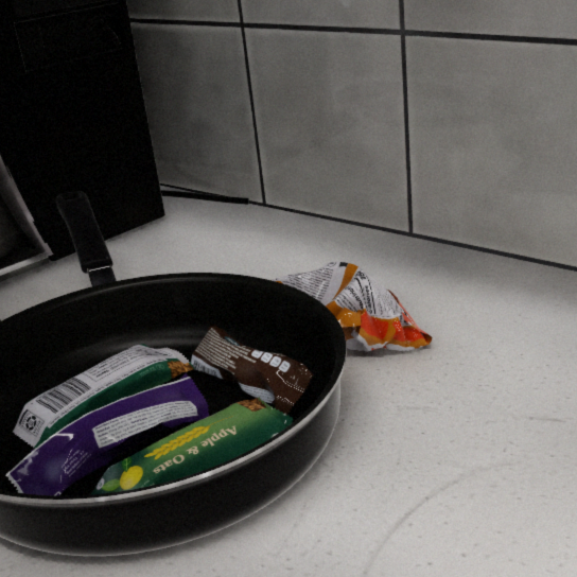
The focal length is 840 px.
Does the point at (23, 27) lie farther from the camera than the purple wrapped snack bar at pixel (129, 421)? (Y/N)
Y
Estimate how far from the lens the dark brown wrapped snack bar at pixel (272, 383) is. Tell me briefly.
Depth: 591 mm.
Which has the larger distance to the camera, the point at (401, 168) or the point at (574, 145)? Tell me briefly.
The more distant is the point at (401, 168).
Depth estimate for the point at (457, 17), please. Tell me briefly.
741 mm or so.
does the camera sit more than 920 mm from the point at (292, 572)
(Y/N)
N
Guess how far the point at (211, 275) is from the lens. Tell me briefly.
Estimated at 685 mm.
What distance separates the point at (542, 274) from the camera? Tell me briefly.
Around 763 mm.
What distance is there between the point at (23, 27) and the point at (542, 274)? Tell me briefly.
It comes to 539 mm.
